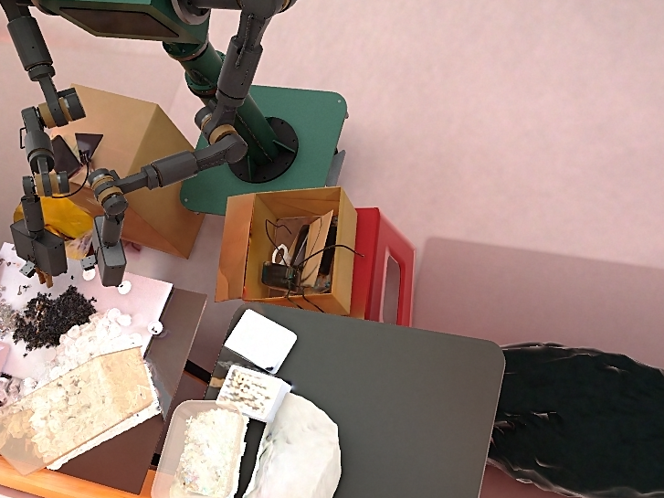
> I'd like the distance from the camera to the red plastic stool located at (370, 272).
2.19 meters or so.
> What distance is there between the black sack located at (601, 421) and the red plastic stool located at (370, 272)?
~0.73 meters
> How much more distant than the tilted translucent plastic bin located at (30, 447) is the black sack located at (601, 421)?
0.38 meters more distance.
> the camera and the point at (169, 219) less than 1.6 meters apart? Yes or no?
no
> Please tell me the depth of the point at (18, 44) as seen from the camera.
Depth: 2.05 meters.
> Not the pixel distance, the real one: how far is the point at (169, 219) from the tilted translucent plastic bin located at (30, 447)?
roughly 1.21 meters
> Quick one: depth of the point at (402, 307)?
About 2.44 meters from the camera.
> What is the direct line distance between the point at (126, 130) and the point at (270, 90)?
They're about 0.52 meters apart.
